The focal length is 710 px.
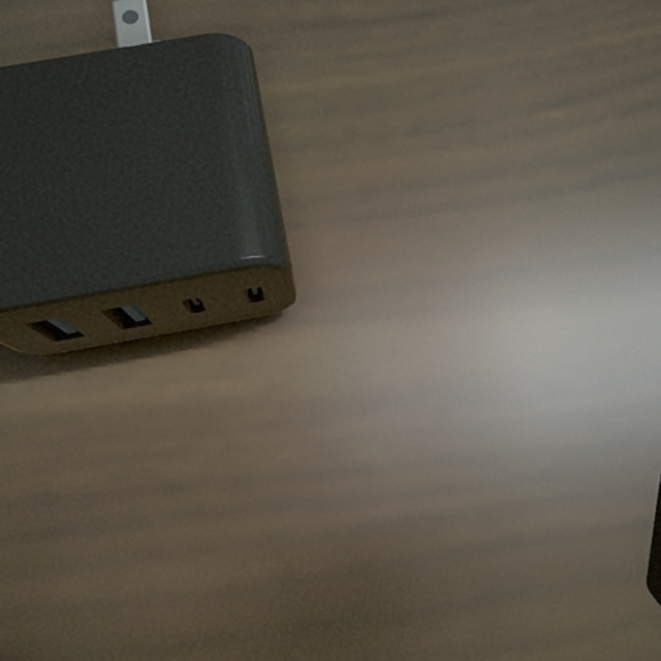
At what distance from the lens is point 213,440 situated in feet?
0.440

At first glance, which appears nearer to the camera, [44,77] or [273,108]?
[44,77]

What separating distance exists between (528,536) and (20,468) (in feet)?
0.312

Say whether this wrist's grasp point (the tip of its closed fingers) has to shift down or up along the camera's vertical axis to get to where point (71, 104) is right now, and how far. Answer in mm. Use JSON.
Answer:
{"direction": "up", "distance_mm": 54}

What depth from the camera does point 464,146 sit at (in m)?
0.148

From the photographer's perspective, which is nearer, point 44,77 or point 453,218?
point 44,77

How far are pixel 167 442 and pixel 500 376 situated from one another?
0.212ft

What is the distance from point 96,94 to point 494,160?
3.11 inches

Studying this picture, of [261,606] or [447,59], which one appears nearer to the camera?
[261,606]

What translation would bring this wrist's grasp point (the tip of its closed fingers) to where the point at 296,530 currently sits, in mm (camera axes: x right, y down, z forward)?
(-4, 20, 57)

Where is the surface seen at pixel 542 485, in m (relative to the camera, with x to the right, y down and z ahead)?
(0.039, 0.029, 0.132)

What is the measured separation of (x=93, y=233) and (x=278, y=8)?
0.251ft

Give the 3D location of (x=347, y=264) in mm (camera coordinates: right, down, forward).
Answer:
(3, -13, 142)

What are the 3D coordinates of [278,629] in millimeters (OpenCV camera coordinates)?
(-9, 53, 126)

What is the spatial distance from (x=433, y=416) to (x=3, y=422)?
82 mm

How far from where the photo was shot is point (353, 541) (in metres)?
0.130

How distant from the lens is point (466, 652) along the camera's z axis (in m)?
0.125

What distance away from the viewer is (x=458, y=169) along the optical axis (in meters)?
0.147

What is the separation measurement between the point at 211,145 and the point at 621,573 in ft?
0.341

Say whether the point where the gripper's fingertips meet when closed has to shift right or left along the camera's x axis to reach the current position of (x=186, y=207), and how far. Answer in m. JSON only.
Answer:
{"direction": "left", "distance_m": 0.020}

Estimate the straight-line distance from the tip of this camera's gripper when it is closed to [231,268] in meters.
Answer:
0.047

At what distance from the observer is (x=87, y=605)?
127 mm

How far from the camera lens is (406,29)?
155mm

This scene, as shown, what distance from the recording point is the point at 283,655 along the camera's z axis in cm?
12.5

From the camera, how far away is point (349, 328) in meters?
0.139
